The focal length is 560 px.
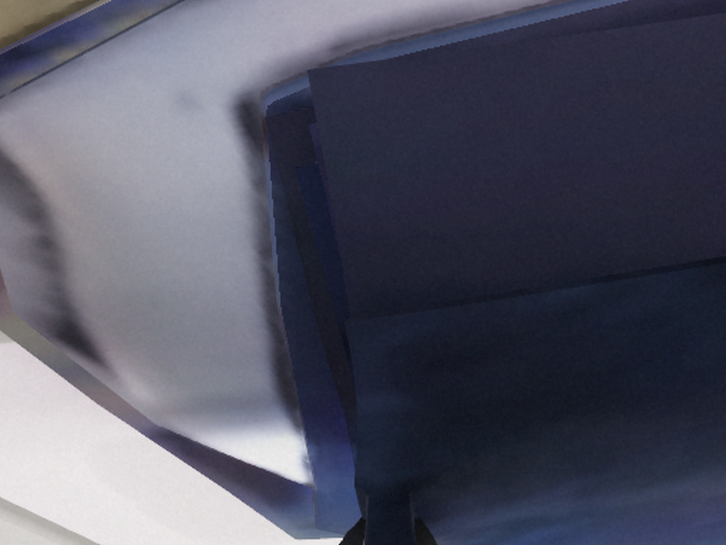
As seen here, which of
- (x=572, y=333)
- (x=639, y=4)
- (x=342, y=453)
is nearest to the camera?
(x=639, y=4)

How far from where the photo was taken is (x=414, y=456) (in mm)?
102

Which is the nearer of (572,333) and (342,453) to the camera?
(572,333)

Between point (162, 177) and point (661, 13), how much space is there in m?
0.063

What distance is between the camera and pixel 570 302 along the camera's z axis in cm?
7.1

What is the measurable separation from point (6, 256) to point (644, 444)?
0.115 meters

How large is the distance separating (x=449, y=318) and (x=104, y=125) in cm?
4.9

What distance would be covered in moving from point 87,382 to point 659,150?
0.383ft

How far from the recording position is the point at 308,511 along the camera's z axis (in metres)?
0.186

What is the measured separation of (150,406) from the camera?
12.9cm

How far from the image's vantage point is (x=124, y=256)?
0.090 metres

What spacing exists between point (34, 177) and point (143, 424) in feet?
0.257

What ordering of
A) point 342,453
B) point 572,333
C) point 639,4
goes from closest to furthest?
point 639,4 → point 572,333 → point 342,453

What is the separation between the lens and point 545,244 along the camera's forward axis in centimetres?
6.7

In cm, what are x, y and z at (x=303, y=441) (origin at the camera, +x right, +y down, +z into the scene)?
(-1.3, 4.0, 14.1)

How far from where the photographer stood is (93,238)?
87mm

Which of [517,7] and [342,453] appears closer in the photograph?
[517,7]

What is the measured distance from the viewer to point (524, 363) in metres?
0.083

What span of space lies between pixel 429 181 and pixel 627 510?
0.373ft

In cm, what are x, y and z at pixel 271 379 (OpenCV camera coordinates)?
(-1.8, 2.1, 11.8)

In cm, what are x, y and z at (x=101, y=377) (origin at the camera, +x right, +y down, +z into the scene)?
(-5.2, 2.0, 12.0)

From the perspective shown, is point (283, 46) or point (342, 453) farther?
point (342, 453)

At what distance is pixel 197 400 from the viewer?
0.413ft
